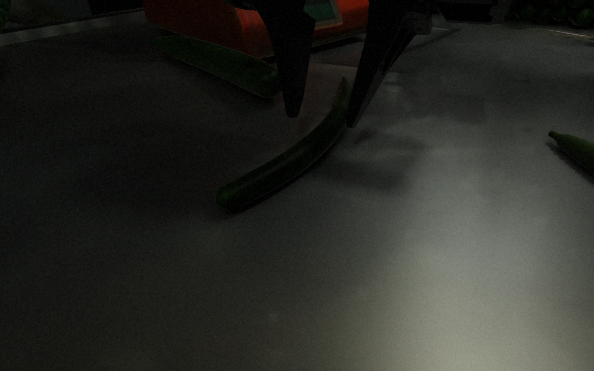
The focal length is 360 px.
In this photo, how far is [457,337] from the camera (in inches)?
5.07

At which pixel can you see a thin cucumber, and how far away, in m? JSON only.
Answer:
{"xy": [270, 173], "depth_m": 0.194}

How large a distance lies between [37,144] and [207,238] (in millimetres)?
167

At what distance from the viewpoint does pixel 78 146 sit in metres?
0.248

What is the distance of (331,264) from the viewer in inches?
6.22

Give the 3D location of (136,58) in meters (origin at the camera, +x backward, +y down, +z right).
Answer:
(-0.437, -0.153, -0.194)

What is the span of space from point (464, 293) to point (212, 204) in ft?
0.414

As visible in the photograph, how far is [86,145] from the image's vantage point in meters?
0.249

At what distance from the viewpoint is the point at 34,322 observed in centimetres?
13.3

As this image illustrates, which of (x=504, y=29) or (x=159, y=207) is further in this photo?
(x=504, y=29)

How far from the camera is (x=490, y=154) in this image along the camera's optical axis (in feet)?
0.793

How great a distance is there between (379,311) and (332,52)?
397 millimetres

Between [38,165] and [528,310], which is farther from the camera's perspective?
[38,165]

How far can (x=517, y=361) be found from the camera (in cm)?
12.1

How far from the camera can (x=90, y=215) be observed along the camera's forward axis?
18.5 cm

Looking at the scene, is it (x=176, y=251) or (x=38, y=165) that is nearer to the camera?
(x=176, y=251)

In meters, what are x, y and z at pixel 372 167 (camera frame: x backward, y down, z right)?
(-0.227, -0.011, 0.047)

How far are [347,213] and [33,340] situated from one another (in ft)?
0.455
